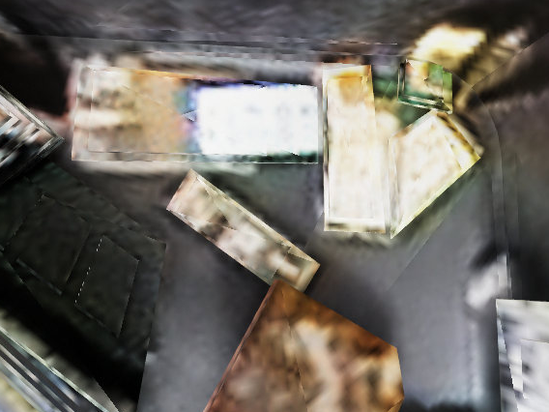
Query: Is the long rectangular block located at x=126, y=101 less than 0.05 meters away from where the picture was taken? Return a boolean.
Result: false
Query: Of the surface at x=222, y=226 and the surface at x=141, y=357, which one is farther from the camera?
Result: Between the surface at x=222, y=226 and the surface at x=141, y=357, the one that lies farther from the camera is the surface at x=222, y=226.
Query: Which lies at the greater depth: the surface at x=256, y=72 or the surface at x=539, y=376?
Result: Of the surface at x=256, y=72 and the surface at x=539, y=376, the one with the larger depth is the surface at x=256, y=72.
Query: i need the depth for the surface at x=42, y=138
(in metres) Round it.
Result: The depth of the surface at x=42, y=138 is 0.10 meters.
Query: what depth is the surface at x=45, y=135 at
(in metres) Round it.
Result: In this image, the depth of the surface at x=45, y=135 is roughly 0.10 meters.
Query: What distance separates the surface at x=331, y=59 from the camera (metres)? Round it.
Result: The image puts the surface at x=331, y=59 at a depth of 0.11 meters.
